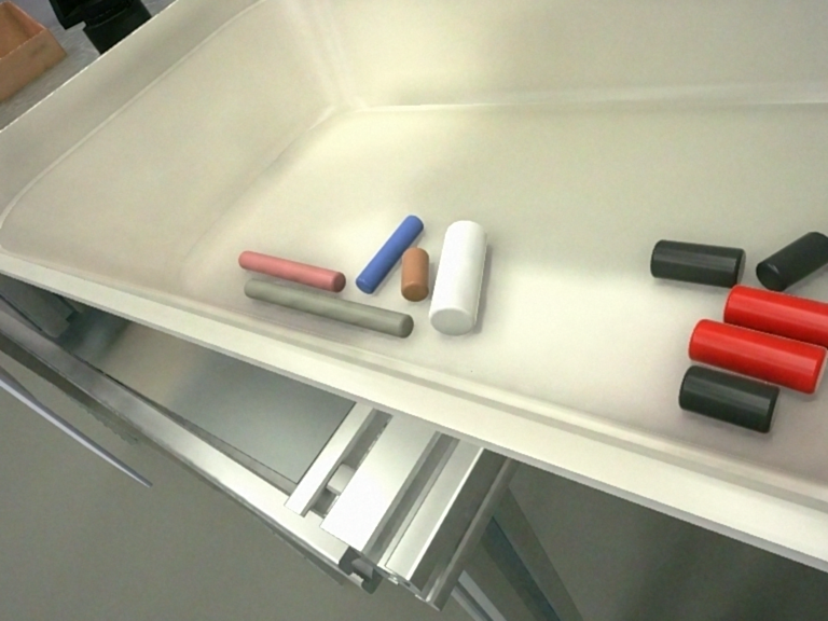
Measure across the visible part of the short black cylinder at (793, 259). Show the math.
Actual span ≈ 1.1 cm
Endpoints: (785, 247), (805, 278)
Span in the image = √((805 − 785)² + (278 − 247)²) = 37 px
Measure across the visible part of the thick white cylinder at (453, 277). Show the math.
Actual span ≈ 1.8 cm
Endpoints: (436, 275), (481, 281)
Span in the image = √((481 − 436)² + (281 − 275)²) = 45 px
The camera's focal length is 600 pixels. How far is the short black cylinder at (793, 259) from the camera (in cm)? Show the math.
Depth = focal length × actual span ÷ span in the image = 600 × 1.1 ÷ 37 = 17.8 cm
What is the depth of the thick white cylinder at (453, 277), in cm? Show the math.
Depth = focal length × actual span ÷ span in the image = 600 × 1.8 ÷ 45 = 24.0 cm
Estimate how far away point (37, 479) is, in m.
1.474
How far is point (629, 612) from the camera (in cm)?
81.3
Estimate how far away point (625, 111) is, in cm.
29.3
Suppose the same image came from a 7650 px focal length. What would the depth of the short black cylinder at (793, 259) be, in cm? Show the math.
Depth = focal length × actual span ÷ span in the image = 7650 × 1.1 ÷ 37 = 227.4 cm
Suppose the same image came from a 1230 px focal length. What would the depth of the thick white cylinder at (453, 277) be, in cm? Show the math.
Depth = focal length × actual span ÷ span in the image = 1230 × 1.8 ÷ 45 = 49.2 cm
